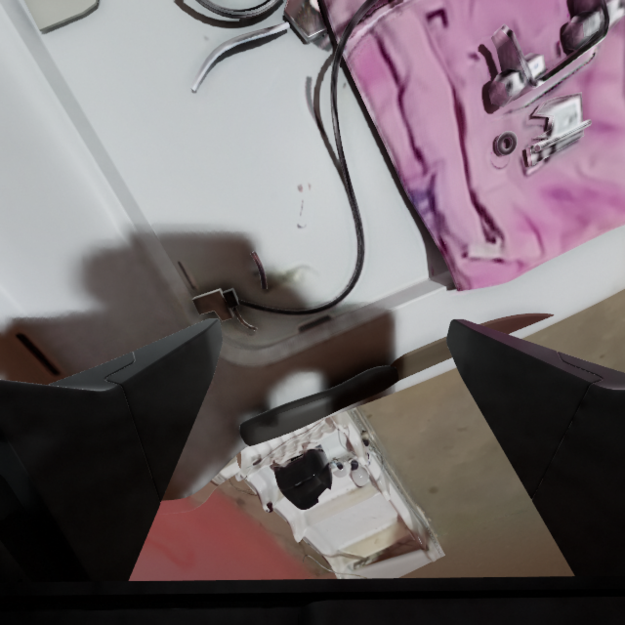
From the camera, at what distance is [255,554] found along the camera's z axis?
1.14m

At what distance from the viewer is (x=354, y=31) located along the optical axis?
0.14m

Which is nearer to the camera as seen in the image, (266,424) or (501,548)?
(266,424)

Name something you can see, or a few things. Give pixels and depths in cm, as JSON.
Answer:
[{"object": "gray handled knife", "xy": [280, 424], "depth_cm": 17.9}, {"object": "long curved white strip", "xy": [223, 47], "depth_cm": 13.8}, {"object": "black cord", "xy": [208, 305], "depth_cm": 17.3}]

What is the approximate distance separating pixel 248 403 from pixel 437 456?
1139 millimetres

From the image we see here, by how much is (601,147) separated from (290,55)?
0.18m

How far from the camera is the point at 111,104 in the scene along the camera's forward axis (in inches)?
5.65

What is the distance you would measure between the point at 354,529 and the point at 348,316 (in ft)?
4.15

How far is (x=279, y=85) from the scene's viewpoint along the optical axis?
0.493 ft

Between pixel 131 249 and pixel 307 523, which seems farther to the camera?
pixel 307 523

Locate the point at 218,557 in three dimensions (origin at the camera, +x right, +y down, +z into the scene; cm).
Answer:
(-35.8, 93.0, 111.6)

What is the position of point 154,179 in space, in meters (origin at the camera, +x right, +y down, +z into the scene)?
(-0.084, -0.071, 0.156)

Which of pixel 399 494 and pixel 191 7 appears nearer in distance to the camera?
pixel 191 7

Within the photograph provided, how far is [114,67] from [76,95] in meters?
0.02

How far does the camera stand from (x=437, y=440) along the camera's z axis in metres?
1.06

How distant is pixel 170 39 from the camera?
139 mm

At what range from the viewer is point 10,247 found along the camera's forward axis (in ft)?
0.37

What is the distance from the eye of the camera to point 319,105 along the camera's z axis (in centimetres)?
15.5
